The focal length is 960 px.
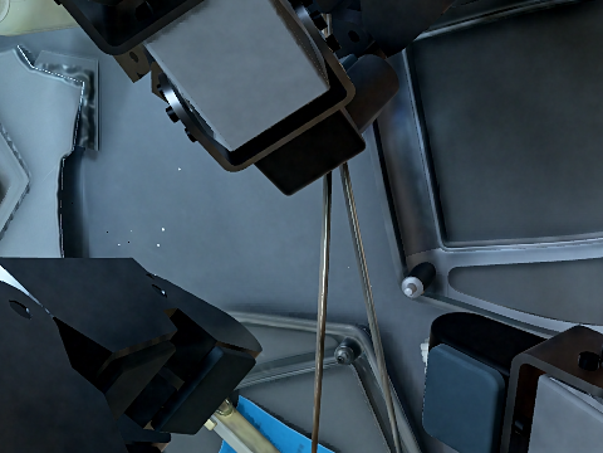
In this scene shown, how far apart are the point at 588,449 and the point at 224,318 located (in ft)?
0.267

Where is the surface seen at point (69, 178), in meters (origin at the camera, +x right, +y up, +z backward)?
(-0.122, 0.026, -0.507)

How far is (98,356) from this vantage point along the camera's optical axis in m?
0.144

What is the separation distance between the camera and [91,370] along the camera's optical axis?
145 mm

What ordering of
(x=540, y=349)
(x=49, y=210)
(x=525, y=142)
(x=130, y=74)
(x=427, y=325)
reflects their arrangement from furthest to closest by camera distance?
(x=49, y=210) > (x=427, y=325) > (x=525, y=142) > (x=130, y=74) > (x=540, y=349)

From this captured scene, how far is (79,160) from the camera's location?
0.501m

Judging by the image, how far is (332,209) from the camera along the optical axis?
0.451 metres

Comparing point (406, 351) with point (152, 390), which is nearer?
point (152, 390)

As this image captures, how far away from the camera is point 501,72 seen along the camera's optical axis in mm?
399

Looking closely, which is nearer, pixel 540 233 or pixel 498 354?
pixel 498 354

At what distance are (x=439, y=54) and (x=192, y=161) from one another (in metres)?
0.136

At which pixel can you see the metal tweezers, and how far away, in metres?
(352, 222), 0.251 metres

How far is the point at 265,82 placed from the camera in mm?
205

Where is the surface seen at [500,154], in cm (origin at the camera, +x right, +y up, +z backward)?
(8.4, 3.1, -40.8)

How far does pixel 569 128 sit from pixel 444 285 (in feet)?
0.279

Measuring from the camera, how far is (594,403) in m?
0.177

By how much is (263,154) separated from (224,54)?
3.1 cm

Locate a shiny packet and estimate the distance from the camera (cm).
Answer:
[88, 71], 48.0 cm

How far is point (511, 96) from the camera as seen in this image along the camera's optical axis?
1.312 ft
